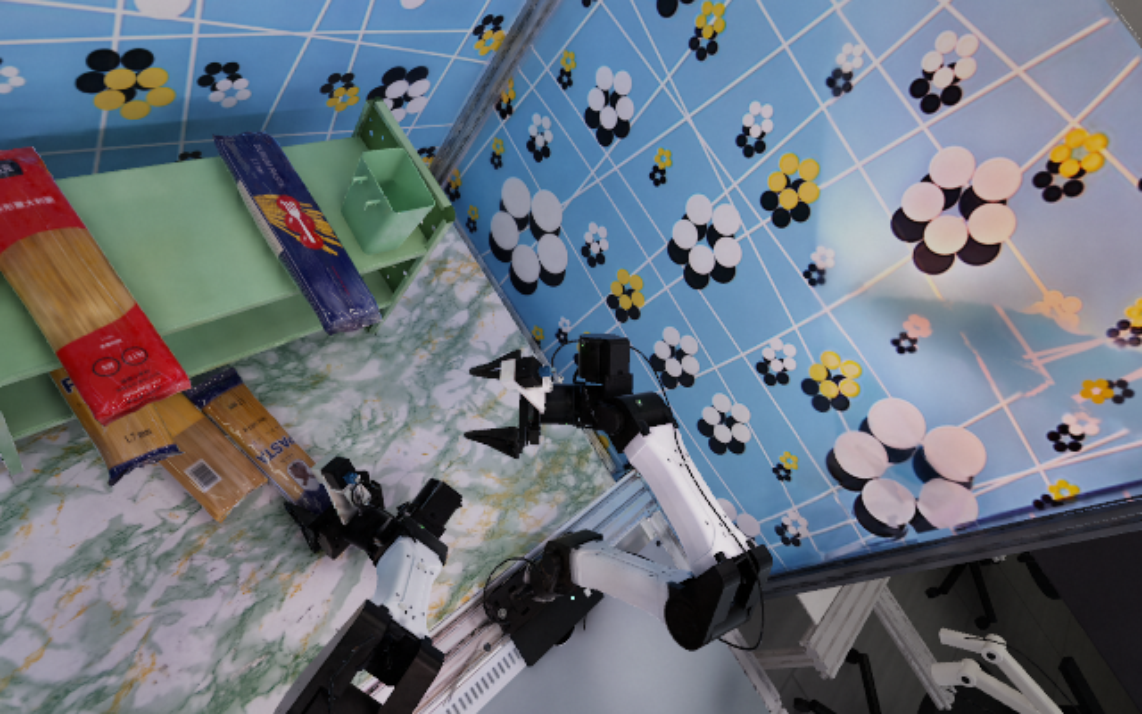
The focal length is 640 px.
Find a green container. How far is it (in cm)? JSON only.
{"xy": [389, 197], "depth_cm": 84.5}
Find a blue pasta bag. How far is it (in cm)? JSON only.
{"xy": [341, 306], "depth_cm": 73.5}
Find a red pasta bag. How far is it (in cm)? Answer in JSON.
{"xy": [134, 368], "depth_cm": 60.4}
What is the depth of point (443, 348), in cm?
116.1
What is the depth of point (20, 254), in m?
0.60
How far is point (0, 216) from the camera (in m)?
0.60
